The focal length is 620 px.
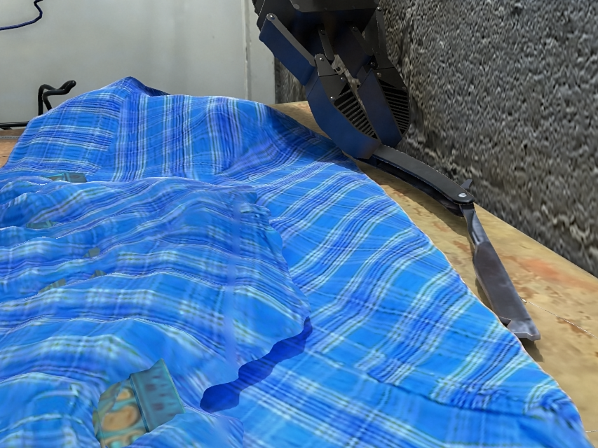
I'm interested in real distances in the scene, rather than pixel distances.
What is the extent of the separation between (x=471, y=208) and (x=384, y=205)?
0.166 ft

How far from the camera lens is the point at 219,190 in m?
0.370

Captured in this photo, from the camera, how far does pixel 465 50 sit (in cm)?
41.9

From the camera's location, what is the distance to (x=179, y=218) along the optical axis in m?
0.326

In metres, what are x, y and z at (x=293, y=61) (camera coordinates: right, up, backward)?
(-0.004, 0.122, -0.465)

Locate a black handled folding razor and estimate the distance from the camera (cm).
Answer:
(383, 155), 44.7 cm

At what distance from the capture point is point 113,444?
186mm

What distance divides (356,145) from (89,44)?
0.447m

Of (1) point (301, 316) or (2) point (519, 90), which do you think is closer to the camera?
(1) point (301, 316)

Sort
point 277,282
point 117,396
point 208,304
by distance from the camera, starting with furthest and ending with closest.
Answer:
point 277,282 > point 208,304 > point 117,396

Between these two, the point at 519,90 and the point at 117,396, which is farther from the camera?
the point at 519,90

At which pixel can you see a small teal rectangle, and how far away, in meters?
(143, 392), 0.207 meters

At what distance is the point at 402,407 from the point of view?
0.232m

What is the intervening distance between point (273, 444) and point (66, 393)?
0.072m

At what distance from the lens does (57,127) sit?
1.537ft

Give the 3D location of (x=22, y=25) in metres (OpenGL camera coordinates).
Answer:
(-0.309, 0.222, -0.686)

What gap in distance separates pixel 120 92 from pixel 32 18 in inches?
11.95

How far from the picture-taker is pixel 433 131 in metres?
0.474

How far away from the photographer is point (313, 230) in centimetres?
36.1
